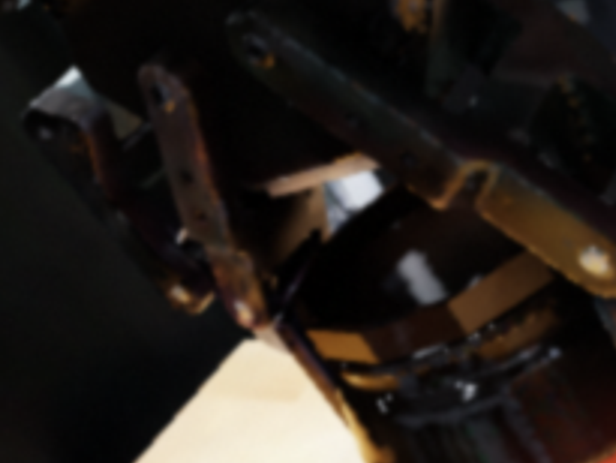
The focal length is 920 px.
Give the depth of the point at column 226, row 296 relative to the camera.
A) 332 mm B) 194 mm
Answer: B) 194 mm
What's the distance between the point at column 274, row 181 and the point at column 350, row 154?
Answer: 21 mm.
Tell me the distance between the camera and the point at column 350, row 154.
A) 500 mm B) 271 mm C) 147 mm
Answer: C) 147 mm
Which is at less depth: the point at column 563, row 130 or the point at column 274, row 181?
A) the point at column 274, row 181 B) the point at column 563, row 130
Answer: B) the point at column 563, row 130
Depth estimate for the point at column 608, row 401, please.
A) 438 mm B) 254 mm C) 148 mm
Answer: C) 148 mm
